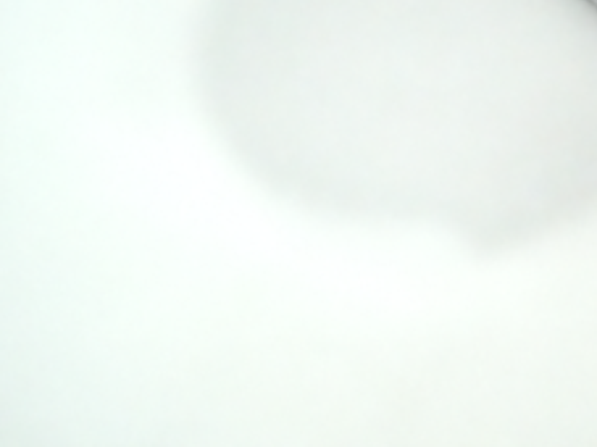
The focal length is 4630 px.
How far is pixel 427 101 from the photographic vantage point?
73.6 centimetres

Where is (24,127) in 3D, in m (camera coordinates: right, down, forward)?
(-0.043, -0.015, 0.735)

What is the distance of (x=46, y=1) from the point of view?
29.48 inches

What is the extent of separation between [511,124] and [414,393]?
52 millimetres

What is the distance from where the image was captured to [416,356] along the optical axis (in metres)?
0.71

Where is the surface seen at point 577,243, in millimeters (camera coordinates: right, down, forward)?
(43, 3, 720)

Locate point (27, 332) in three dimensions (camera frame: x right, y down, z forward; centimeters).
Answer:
(-4.2, 1.7, 71.4)

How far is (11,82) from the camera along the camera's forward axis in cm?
74.0

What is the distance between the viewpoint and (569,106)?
2.411 ft

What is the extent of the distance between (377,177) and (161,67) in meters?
0.04

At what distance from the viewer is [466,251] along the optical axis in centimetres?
72.0

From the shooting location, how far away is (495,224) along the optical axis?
2.371ft

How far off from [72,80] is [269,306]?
5.4 centimetres

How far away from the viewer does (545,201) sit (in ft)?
2.38

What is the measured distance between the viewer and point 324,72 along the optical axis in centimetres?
74.0
